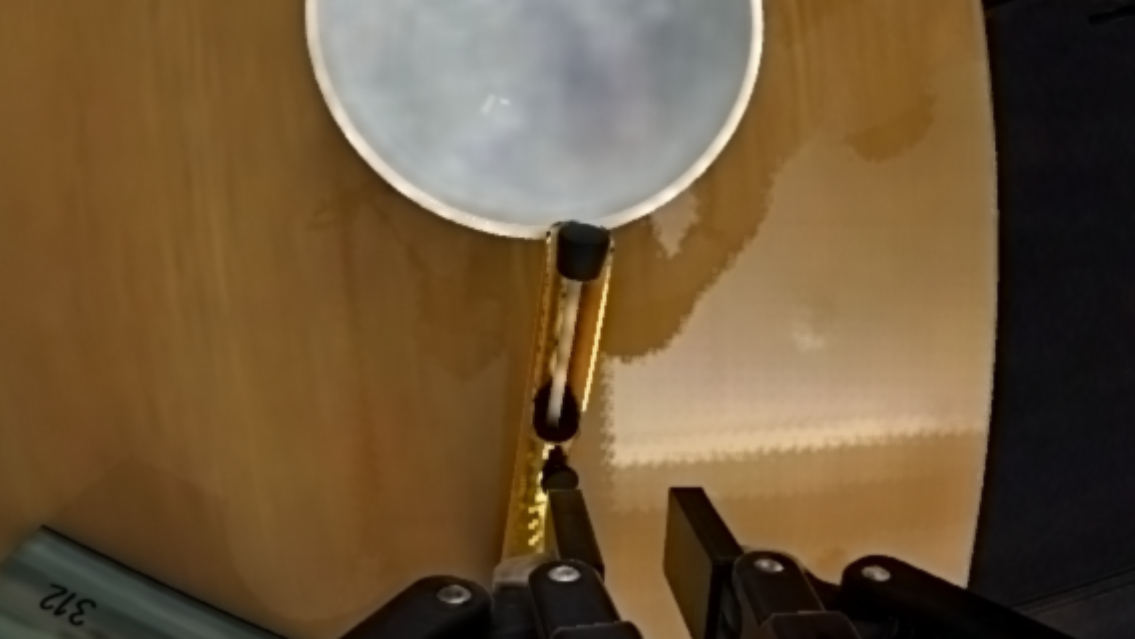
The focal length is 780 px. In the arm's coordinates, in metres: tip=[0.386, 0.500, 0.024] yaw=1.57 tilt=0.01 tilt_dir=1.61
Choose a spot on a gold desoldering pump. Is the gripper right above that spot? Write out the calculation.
Gold desoldering pump: at (545, 404)
Where the gripper would land: (580, 430)
Gap right in the image ~ -0.010 m
Gap up in the image ~ 0.005 m
Image right, in the arm's axes = (cos(yaw), sin(yaw)) = (cos(1.57), sin(1.57)) = (0.001, 1.000)
Image up, in the arm's axes = (-sin(yaw), cos(yaw)) = (-1.000, 0.001)
Move = gap right * image right + gap up * image up = -0.010 * (0.001, 1.000) + 0.005 * (-1.000, 0.001) = (-0.005, -0.010) m
Goal = tip + move = (0.386, 0.500) + (-0.005, -0.010) = (0.381, 0.490) m
Distance to move = sqrt((-0.005)**2 + (-0.010)**2) = 0.011 m
Lined up (within 0.02 m)? 0.011 < 0.02, so yes
